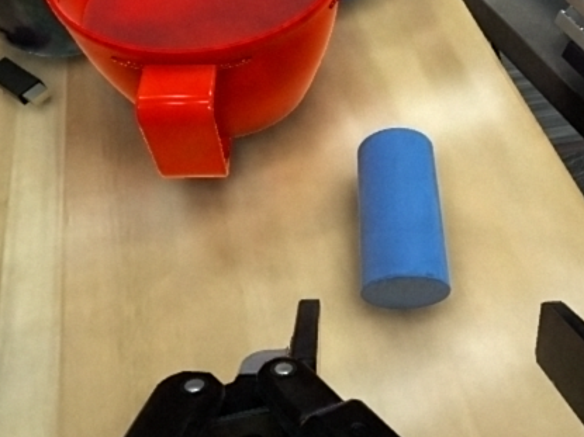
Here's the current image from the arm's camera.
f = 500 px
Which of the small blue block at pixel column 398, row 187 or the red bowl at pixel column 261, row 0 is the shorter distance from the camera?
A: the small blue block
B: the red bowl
A
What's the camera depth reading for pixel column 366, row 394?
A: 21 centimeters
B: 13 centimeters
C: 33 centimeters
A
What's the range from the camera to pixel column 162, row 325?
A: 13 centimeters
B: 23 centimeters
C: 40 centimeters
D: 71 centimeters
B
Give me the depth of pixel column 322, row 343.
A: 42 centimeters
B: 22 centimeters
B
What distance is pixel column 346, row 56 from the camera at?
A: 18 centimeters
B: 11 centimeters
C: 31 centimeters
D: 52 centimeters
C
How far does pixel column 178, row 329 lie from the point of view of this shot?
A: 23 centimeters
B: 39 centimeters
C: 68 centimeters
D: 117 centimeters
A
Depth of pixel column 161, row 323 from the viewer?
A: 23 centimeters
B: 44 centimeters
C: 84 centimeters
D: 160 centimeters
A
